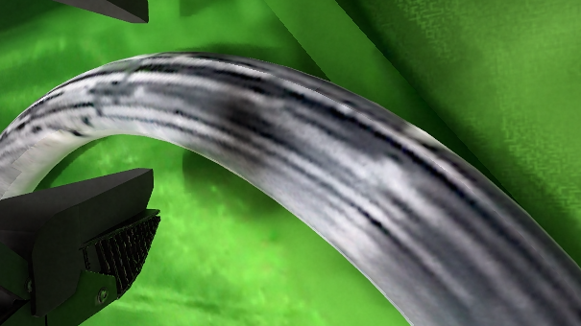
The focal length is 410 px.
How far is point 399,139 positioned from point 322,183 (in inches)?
1.12

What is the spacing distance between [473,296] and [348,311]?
2.62 inches

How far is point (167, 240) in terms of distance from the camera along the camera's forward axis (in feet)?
0.710

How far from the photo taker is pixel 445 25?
141mm

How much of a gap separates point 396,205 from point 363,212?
0.011 meters

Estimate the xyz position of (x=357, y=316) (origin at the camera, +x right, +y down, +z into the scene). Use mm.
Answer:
(28, 64, 170)

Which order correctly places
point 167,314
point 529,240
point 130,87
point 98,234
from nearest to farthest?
point 529,240, point 98,234, point 130,87, point 167,314

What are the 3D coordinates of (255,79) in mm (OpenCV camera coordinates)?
(-12, -30, 147)

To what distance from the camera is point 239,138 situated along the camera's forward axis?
14.8 cm

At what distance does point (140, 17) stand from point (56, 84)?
0.108 m

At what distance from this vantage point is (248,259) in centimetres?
19.3

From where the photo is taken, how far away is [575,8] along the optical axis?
0.405 ft

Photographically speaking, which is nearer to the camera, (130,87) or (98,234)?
(98,234)

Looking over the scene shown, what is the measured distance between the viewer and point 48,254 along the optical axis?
0.111 meters

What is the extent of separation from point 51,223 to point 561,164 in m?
0.154

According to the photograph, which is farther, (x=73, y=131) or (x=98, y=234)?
(x=73, y=131)

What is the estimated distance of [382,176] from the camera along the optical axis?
0.414 feet

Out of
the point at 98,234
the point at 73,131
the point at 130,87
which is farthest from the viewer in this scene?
the point at 73,131

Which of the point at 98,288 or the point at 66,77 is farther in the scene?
the point at 66,77

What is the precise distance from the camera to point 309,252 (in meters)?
0.177

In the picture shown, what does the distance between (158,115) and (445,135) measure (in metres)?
0.111

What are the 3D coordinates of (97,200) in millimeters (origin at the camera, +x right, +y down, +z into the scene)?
(-64, 13, 135)

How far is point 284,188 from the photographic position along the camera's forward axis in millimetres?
144
